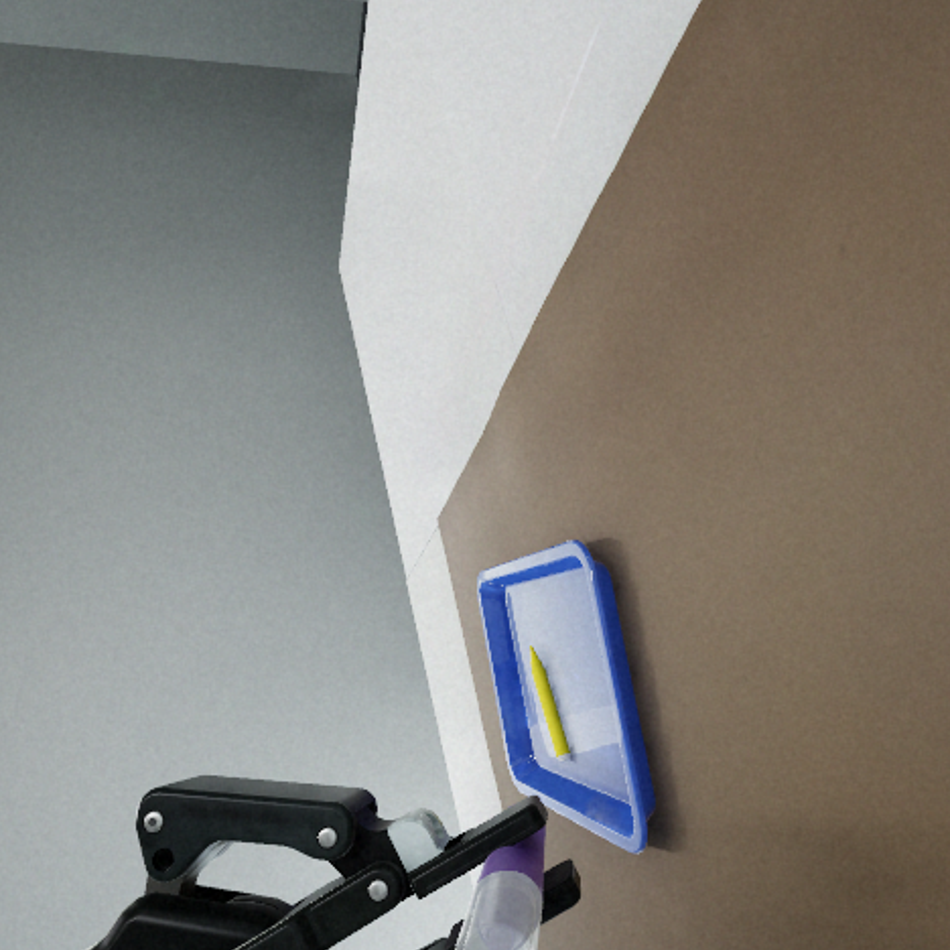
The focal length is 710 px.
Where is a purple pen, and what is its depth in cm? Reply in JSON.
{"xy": [530, 855], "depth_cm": 17.7}
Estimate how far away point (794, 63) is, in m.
0.361
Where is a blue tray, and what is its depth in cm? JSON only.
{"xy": [603, 768], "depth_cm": 67.8}
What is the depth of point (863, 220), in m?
0.336
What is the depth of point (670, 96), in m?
0.456
